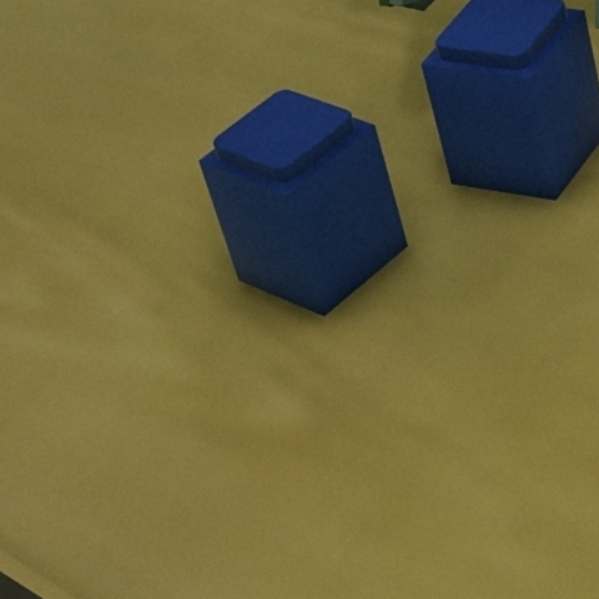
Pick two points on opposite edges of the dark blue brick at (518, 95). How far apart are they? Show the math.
Actual size ≈ 4.5 cm
Opposite edges: (433, 113), (598, 80)
Apparent size = √((598 − 433)² + (113 − 80)²) = 168 px
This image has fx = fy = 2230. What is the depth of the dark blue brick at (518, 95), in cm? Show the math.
Depth = focal length × actual size ÷ apparent size = 2230 × 4.5 ÷ 168 = 59.7 cm
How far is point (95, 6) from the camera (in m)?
0.708
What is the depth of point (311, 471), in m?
0.514
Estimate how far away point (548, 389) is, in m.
0.522
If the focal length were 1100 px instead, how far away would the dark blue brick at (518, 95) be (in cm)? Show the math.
Depth = focal length × actual size ÷ apparent size = 1100 × 4.5 ÷ 168 = 29.5 cm
